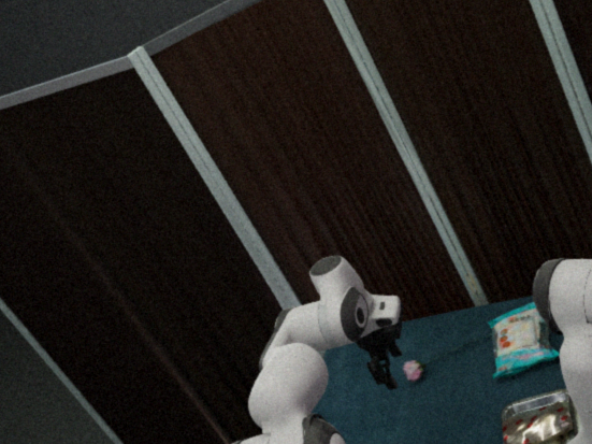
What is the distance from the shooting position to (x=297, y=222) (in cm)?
265.5

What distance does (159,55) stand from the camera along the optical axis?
2386mm

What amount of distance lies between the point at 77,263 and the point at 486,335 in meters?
1.195

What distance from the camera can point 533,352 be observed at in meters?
2.408

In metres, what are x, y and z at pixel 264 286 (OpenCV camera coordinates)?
(-0.085, 0.177, 2.733)

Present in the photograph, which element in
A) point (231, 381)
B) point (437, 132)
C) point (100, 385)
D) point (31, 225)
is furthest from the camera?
point (100, 385)

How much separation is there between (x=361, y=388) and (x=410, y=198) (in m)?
0.524

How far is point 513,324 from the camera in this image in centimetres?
250.1

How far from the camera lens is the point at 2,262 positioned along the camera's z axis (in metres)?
3.019

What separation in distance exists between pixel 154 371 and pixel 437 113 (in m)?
1.301

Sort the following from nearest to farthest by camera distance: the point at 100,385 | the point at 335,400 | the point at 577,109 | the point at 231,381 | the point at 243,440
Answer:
the point at 243,440 → the point at 577,109 → the point at 335,400 → the point at 231,381 → the point at 100,385

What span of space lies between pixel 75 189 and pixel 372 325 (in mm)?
1071

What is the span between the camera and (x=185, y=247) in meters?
2.731

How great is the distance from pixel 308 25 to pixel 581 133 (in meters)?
0.709

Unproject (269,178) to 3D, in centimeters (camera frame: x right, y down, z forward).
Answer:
(-7.0, -11.2, 258.2)

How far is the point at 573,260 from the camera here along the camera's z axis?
155.7cm

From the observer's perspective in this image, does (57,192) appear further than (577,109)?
Yes

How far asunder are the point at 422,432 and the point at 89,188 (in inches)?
42.91

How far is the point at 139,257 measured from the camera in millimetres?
2817

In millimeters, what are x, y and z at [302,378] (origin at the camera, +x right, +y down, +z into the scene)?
(11, 260, 1649)

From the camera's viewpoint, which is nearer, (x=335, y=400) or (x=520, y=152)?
(x=520, y=152)

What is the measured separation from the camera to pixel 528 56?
227.6cm

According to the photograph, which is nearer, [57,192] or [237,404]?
[57,192]
